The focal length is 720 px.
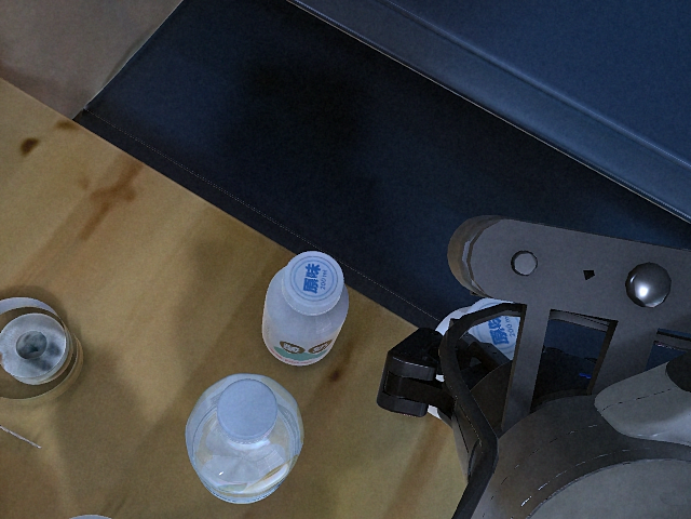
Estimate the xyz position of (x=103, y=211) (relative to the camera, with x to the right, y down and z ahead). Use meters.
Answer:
(-0.200, -0.040, 0.593)

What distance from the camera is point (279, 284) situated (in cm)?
49.0

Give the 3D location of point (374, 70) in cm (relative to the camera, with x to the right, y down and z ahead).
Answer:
(3.7, -24.6, 94.0)

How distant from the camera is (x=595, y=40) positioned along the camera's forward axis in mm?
458

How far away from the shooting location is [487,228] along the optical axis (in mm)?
234

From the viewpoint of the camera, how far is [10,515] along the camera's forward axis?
50.0 cm

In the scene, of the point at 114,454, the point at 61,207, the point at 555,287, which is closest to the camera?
the point at 555,287

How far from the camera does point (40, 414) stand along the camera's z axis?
1.729 ft

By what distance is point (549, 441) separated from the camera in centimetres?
21.5

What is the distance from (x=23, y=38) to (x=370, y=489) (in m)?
0.543

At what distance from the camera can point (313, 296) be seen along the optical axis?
45.8 centimetres

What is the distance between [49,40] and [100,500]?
47.4 cm

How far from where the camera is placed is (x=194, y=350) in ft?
1.839

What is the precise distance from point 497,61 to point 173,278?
30.3 cm

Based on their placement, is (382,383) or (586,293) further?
(382,383)

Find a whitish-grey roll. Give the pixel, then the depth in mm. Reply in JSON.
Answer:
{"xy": [44, 338], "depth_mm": 543}

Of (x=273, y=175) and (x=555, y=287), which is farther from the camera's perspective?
(x=273, y=175)

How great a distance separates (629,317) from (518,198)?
679mm
